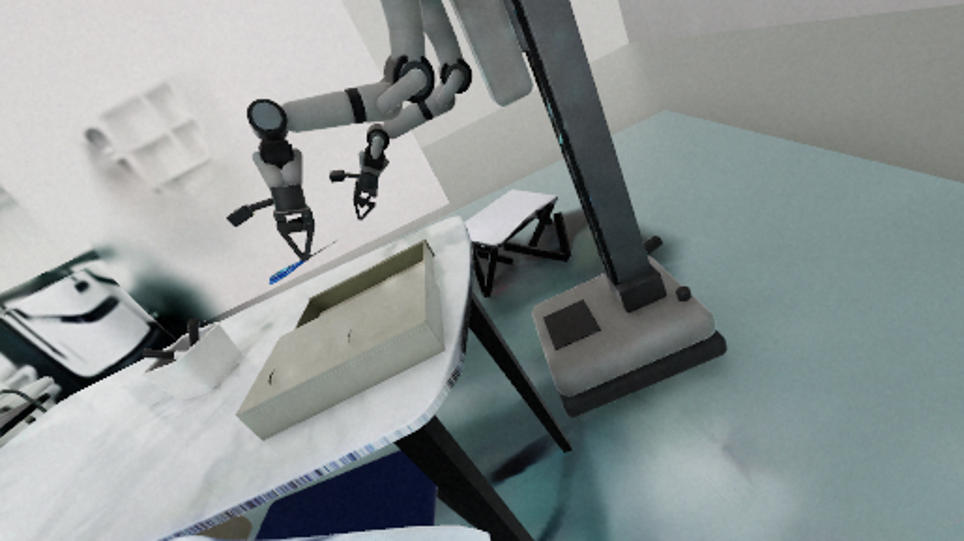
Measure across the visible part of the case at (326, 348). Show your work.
Actual size ≈ 25.5 cm
Opposite edges: (251, 386), (439, 292)
Size in the image = √((439 - 251)² + (386 - 292)²) = 210 px
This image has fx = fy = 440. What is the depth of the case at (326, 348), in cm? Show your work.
Depth = focal length · actual size / size in the image = 440 · 25.5 / 210 = 53.4 cm
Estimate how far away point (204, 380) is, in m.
0.708
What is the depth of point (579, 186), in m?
1.141
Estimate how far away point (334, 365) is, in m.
0.485
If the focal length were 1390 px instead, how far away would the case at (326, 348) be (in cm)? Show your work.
Depth = focal length · actual size / size in the image = 1390 · 25.5 / 210 = 168.8 cm
